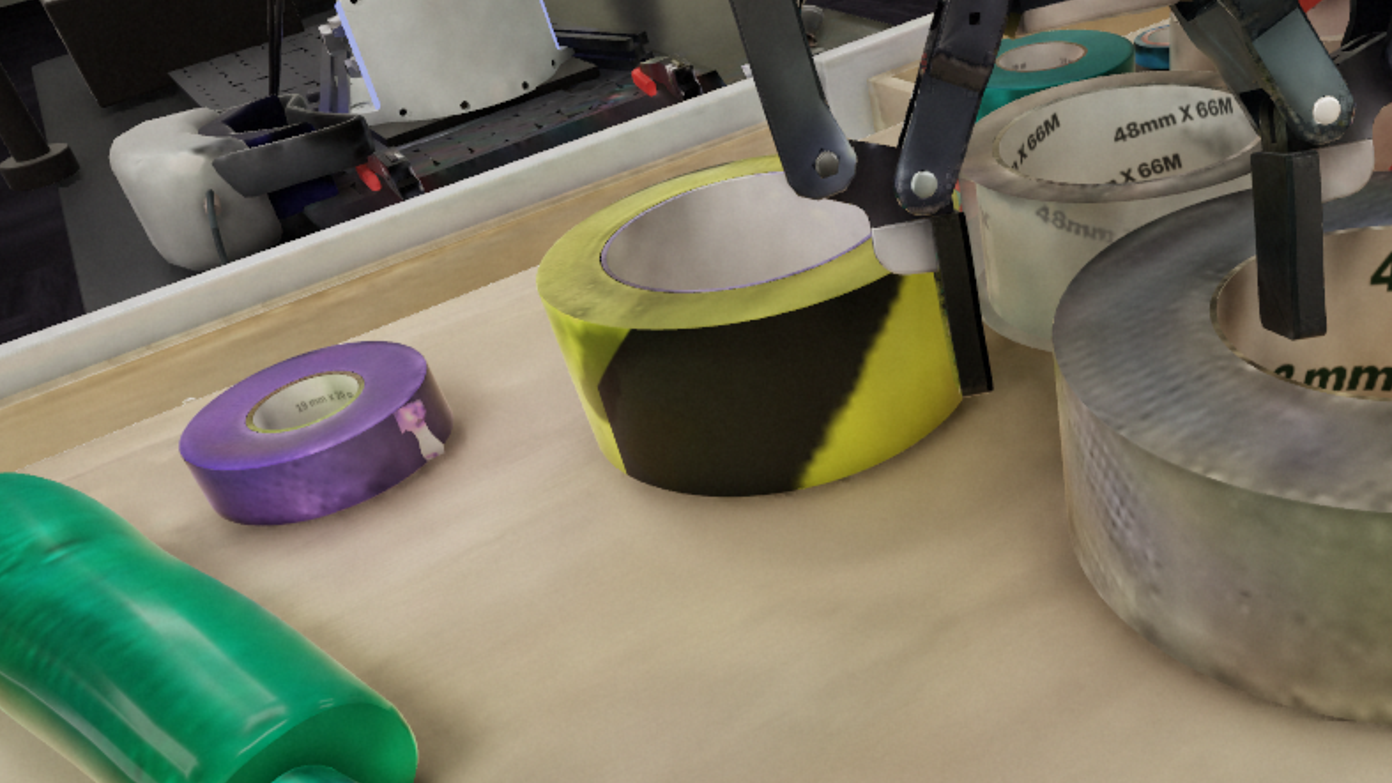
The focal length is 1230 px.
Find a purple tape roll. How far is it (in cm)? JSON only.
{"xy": [391, 423], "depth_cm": 34.5}
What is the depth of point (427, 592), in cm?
30.8
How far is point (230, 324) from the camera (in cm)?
66.8
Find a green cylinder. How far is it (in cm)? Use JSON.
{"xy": [280, 723], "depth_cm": 22.4}
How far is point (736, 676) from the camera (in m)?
0.263
